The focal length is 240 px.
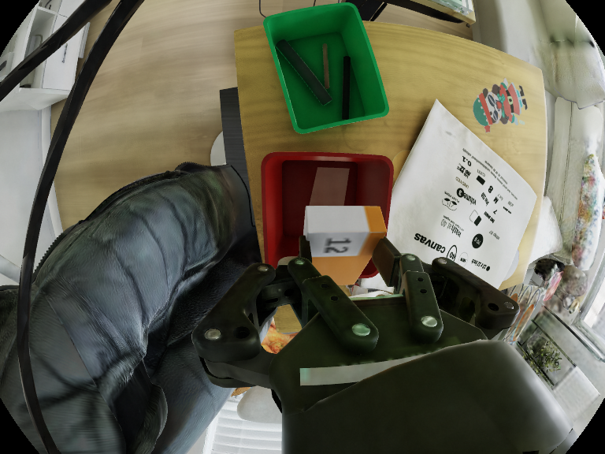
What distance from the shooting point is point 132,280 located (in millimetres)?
181

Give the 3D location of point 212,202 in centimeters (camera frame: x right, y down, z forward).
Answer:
(-14.9, -4.0, 37.5)

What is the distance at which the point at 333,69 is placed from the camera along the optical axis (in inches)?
10.42

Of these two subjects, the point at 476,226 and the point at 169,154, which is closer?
the point at 476,226

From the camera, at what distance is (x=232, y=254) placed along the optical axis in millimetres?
485

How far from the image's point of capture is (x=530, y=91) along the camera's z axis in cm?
25.7

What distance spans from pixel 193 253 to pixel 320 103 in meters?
0.270

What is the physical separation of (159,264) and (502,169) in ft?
1.733

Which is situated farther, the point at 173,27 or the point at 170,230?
the point at 173,27

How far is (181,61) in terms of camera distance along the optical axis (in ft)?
3.251

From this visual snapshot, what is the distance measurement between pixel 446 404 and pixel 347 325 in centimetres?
4.6

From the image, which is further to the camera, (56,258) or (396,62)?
(396,62)

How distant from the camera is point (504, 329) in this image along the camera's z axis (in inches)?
2.86

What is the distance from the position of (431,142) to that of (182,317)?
42.7cm

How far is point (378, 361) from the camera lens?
63 mm

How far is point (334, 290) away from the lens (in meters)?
0.090

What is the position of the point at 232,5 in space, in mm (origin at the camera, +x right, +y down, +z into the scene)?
(-388, -1230, 887)
